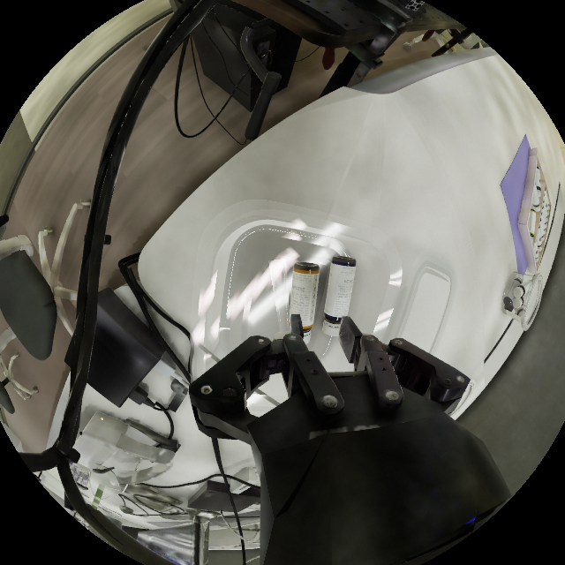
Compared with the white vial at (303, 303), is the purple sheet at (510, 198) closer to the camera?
no
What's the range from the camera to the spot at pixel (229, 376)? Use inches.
approximately 3.3 in
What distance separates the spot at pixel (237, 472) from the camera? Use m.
approximately 0.297 m
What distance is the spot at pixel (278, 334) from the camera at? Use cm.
approximately 13.8 cm
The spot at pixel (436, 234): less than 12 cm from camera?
no
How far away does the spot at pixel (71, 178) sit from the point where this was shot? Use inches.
approximately 25.9 in
